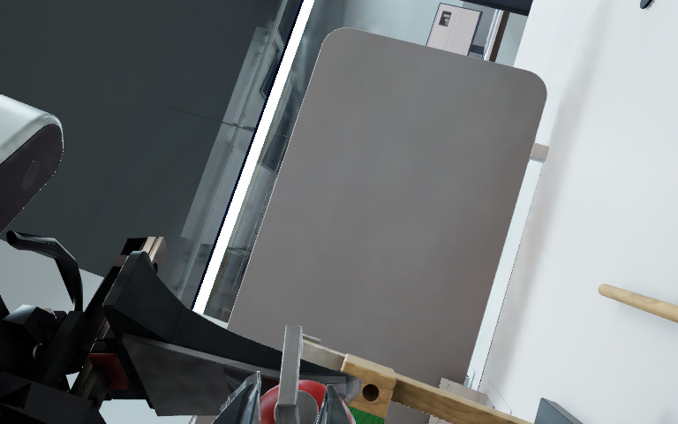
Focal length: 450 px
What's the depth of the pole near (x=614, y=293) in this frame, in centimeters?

The pole near (x=614, y=293) has a depth from the camera of 26.8 centimeters.

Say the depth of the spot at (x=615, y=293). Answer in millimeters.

In camera coordinates, the spot at (x=615, y=293) has a depth of 267 millimeters.

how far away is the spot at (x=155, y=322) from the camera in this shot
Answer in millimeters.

The camera sees the spot at (x=155, y=322) at a depth of 141 millimeters.

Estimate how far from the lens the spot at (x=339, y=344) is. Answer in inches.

From where the picture was taken, the spot at (x=339, y=344) is about 23.4 inches away.

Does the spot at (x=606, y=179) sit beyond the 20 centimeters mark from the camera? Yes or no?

Yes

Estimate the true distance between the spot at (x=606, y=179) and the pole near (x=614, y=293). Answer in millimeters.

Straight-line distance, the spot at (x=606, y=179) to the pole near (x=614, y=293): 136 millimeters.

